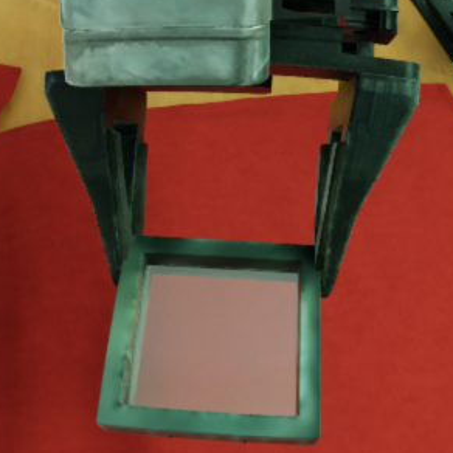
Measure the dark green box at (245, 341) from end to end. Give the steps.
Physical size ~ 6.8 cm
Edges: (108, 334), (320, 346)
Apparent size = sqrt((320 - 108)**2 + (346 - 334)**2) = 212 px
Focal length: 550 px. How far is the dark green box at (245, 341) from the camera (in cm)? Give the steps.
Depth = focal length * physical size / apparent size = 550 * 6.8 / 212 = 17.6 cm
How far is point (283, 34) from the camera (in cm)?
14.9
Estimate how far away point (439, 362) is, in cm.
32.0
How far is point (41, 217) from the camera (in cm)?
36.4
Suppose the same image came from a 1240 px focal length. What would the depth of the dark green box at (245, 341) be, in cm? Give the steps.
Depth = focal length * physical size / apparent size = 1240 * 6.8 / 212 = 39.8 cm
